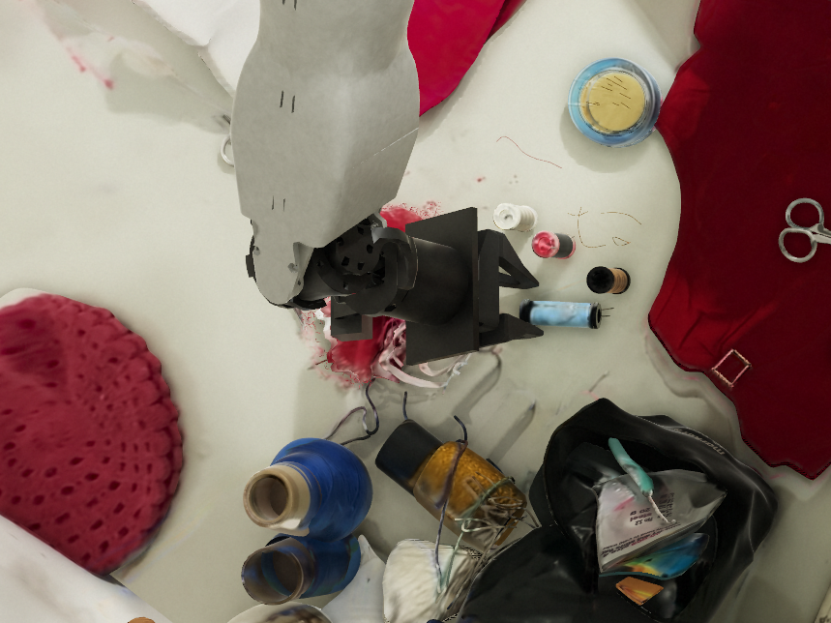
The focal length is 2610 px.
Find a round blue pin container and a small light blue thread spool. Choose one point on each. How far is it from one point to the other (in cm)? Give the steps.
Round blue pin container: at (615, 116), depth ≈ 186.1 cm
Small light blue thread spool: at (591, 313), depth ≈ 187.4 cm
Gap across the image ≈ 14.2 cm
Depth gap = 187.4 - 186.1 = 1.3 cm
Straight-line distance = √(gap across the image² + depth gap²) = √(14.2² + 1.3²) = 14.3 cm
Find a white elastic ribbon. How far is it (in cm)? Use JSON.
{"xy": [400, 376], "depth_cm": 191.8}
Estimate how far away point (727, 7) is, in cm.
185.1
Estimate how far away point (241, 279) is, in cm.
196.3
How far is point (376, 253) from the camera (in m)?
1.724
